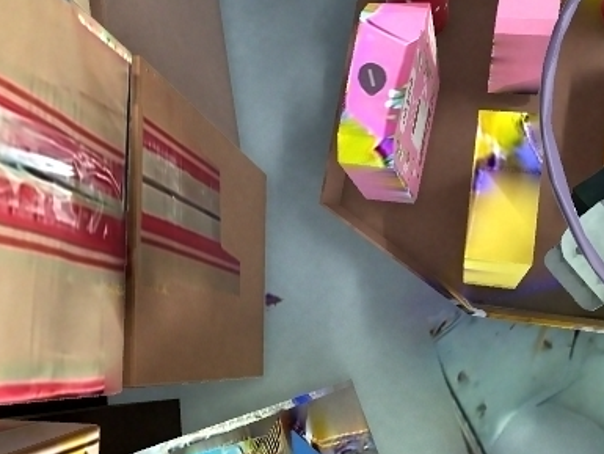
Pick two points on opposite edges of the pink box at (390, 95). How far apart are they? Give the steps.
Actual span: about 17.8 cm
Opposite edges: (371, 199), (408, 3)
Apparent span = sqrt((408 - 371)^2 + (199 - 3)^2) = 199 px
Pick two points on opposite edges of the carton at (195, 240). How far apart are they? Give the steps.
Actual span: about 22.1 cm
Opposite edges: (192, 383), (199, 111)
Apparent span = sqrt((199 - 192)^2 + (383 - 111)^2) = 272 px
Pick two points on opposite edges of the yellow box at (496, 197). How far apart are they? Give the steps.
Actual span: about 4.6 cm
Opposite edges: (470, 195), (538, 202)
Apparent span = sqrt((538 - 470)^2 + (202 - 195)^2) = 68 px
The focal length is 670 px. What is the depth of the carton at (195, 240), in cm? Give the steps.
Depth = focal length * actual span / apparent span = 670 * 22.1 / 272 = 54.4 cm
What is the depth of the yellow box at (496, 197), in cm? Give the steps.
Depth = focal length * actual span / apparent span = 670 * 4.6 / 68 = 45.3 cm
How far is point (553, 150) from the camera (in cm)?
32.4
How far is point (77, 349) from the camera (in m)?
0.39
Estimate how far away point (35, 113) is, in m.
0.35
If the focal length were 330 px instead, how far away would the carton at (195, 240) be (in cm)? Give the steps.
Depth = focal length * actual span / apparent span = 330 * 22.1 / 272 = 26.8 cm
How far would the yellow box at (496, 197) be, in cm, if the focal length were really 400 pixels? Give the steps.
Depth = focal length * actual span / apparent span = 400 * 4.6 / 68 = 27.1 cm
